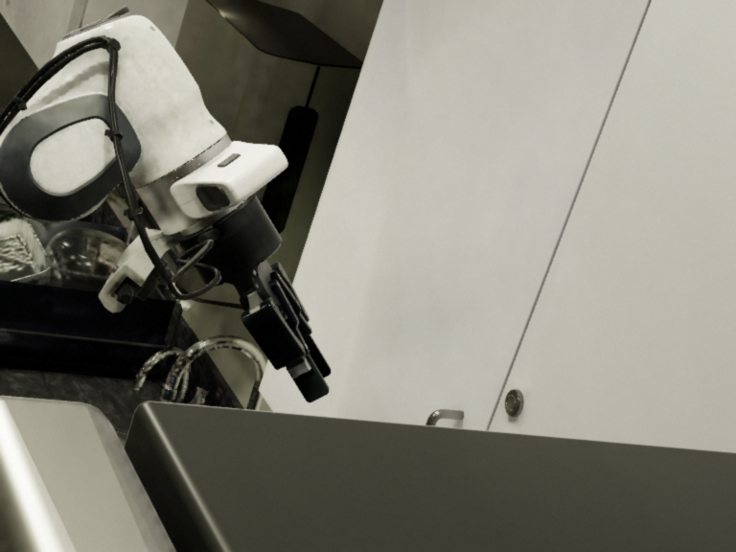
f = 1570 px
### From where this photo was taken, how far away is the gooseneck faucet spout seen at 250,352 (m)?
2.18

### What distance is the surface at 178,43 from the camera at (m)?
2.34

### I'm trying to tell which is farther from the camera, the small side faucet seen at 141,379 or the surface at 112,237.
surface at 112,237

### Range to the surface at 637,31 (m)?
1.15

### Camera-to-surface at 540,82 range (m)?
1.25

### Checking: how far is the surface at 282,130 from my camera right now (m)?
2.12

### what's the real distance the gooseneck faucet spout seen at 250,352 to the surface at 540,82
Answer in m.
1.02

